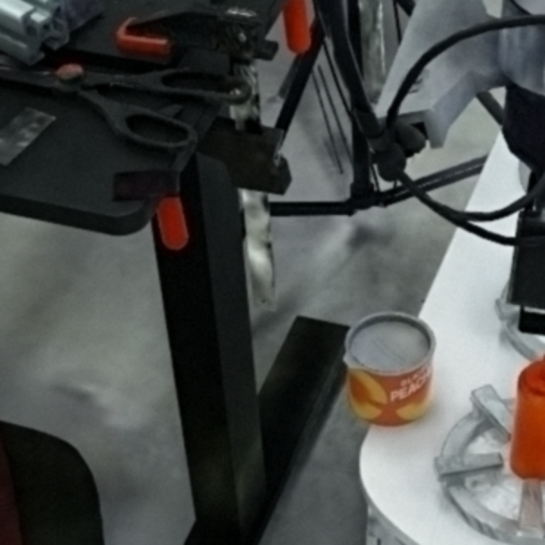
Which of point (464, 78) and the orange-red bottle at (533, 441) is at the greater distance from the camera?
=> the orange-red bottle at (533, 441)
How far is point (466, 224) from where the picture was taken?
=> 84.3 centimeters
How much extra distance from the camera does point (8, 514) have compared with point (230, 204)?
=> 22.0 centimeters
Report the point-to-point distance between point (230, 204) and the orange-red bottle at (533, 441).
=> 39.7 centimeters
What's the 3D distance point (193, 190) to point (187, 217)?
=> 3.1 centimeters
